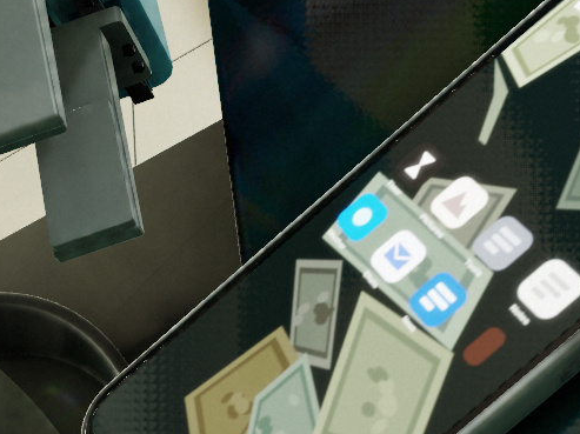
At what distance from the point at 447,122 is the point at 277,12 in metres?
0.098

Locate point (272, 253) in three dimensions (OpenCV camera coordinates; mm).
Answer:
(-4, 9, 250)

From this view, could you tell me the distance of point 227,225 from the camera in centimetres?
47.1

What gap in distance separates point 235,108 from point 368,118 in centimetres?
4.9

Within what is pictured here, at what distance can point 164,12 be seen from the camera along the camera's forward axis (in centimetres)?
186.2

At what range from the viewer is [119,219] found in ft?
0.876

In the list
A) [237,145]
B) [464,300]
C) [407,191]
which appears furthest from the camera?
[237,145]

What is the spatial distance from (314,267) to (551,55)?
0.236 feet

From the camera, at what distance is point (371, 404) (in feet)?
0.690

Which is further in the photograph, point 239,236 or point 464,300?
point 239,236

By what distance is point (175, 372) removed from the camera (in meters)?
0.244

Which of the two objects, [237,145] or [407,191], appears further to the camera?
[237,145]

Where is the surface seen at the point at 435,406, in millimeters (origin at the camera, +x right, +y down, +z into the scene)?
(29, 37, 202)

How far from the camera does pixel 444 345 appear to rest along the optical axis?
0.209 meters

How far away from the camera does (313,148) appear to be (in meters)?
0.281

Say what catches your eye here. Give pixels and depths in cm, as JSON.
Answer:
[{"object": "black smartphone", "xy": [520, 245], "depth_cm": 21.4}]

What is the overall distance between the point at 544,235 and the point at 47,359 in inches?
12.46

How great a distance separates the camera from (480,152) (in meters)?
0.234
